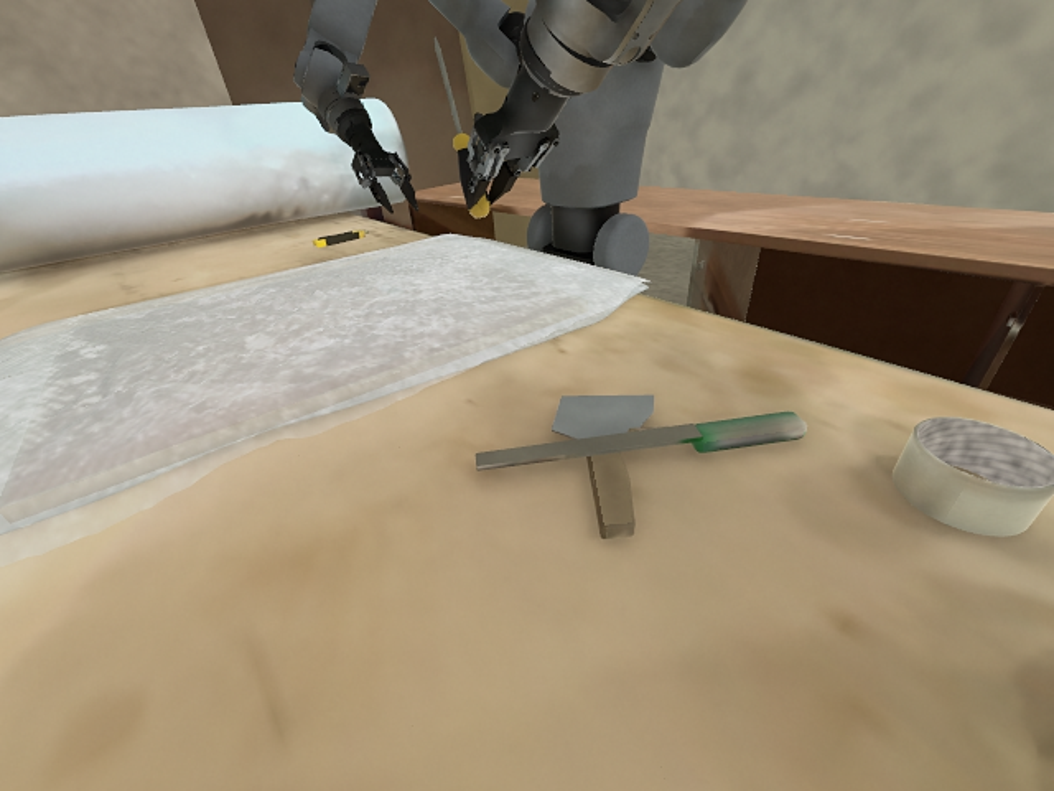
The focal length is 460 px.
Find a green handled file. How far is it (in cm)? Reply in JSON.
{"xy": [758, 435], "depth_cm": 39.8}
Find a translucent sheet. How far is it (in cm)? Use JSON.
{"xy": [117, 417], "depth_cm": 45.1}
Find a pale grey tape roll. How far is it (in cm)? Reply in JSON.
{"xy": [946, 444], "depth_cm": 36.8}
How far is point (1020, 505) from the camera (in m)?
0.299
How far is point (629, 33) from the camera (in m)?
0.315
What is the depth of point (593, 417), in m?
0.437
